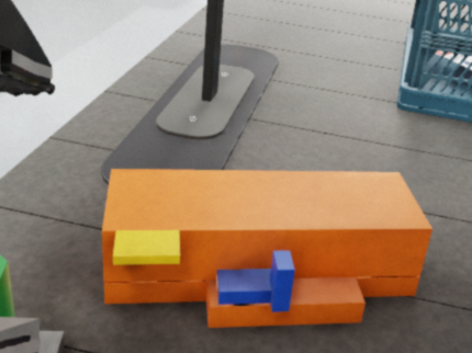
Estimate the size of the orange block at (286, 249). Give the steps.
Physical size ≈ 15.6 cm
Opposite edges: (102, 247), (426, 251)
Size in the image = √((426 - 102)² + (251 - 247)²) = 324 px
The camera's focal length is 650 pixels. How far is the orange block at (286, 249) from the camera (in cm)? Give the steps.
Distance from the camera = focal length × physical size / size in the image = 650 × 15.6 / 324 = 31.3 cm
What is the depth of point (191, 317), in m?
0.31
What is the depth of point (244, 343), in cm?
29.6
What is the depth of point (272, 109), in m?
0.52
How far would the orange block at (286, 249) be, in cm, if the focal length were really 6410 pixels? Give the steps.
Distance from the camera = focal length × physical size / size in the image = 6410 × 15.6 / 324 = 308.6 cm
